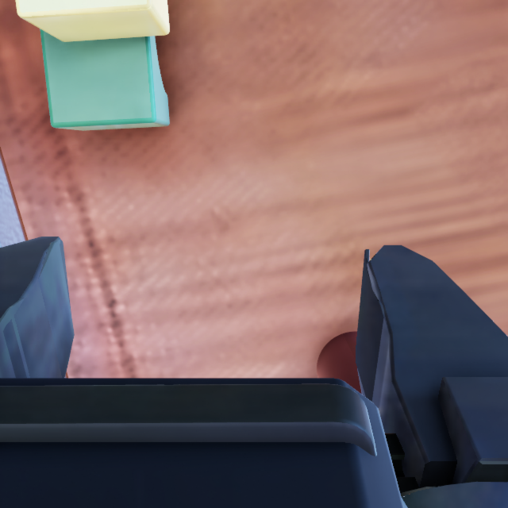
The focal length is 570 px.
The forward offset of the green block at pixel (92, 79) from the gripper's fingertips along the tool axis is 0.07 metres.
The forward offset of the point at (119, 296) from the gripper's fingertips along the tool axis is 0.08 metres.
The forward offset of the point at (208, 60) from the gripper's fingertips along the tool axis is 0.10 metres.
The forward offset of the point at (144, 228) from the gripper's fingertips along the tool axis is 0.09 metres.
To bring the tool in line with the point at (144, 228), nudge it left.
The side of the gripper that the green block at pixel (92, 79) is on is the left.
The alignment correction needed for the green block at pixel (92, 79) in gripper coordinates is 0.04 metres left and 0.02 metres up.
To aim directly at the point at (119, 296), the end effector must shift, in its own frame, down.
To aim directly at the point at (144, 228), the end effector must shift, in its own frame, down.
